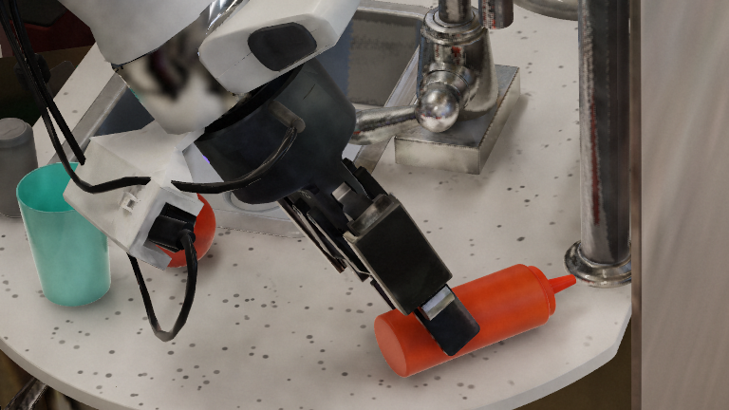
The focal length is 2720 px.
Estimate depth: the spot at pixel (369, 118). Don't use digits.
One hundred fifty-four centimetres
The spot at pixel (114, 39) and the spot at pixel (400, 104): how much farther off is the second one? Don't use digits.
Thirty-one centimetres
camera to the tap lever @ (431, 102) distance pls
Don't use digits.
One hundred fifty-two centimetres
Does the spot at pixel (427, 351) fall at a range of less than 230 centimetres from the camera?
Yes
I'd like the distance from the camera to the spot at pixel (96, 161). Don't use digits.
One hundred thirty-six centimetres
